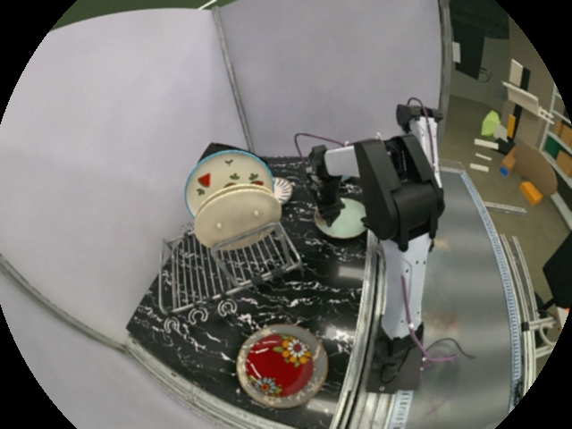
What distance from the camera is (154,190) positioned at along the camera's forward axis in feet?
2.10

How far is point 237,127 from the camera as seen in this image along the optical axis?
1076 mm

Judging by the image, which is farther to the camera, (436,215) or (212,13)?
(212,13)

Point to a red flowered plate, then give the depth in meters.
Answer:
(284, 377), 0.367 meters

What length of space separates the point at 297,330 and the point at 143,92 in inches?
34.44

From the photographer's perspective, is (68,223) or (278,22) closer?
(68,223)

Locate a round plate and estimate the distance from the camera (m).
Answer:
(213,221), 0.350 m

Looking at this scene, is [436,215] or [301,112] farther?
[301,112]

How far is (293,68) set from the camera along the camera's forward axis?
2.677ft

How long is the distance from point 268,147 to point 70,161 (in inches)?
40.29

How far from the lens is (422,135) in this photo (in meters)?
0.39

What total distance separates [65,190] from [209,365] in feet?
2.01

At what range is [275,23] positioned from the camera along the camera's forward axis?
2.181 feet

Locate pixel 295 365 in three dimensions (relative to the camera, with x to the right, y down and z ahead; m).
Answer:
(0.022, 0.346, 0.387)

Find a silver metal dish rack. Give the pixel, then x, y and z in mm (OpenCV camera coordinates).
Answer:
(254, 282), at (-81, 175, 505)

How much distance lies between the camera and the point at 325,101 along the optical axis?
893 millimetres

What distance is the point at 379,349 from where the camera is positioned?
29.9cm

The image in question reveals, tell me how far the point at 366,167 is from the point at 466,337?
55.2 cm

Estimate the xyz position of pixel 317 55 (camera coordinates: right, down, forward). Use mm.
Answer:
(144, -722, 739)

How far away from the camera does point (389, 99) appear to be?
775mm
